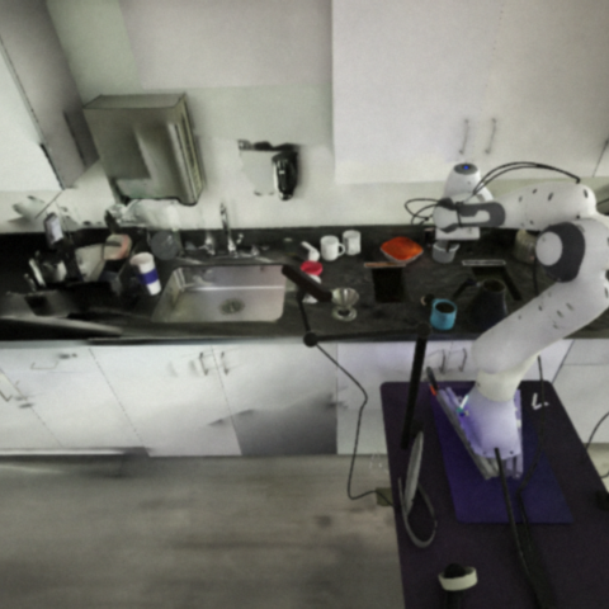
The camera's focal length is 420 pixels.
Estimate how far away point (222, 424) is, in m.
1.922
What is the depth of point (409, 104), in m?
1.280
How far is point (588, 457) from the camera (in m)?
1.257
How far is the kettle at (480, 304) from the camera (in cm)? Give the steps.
True size ≈ 17.0 cm
Edge pixels: (480, 281), (480, 328)
Size in the image = 328 - 281 = 47 px
Depth = focal length · true size / size in the image = 420 · 17.0 / 47 = 151.9 cm
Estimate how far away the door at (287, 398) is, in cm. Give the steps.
True size ≈ 47.2 cm
Edge pixels: (227, 400), (335, 398)
Size in the image = √((335 - 227)² + (400 - 398)²) = 108 px
Depth = focal length · true size / size in the image = 420 · 47.2 / 108 = 183.6 cm
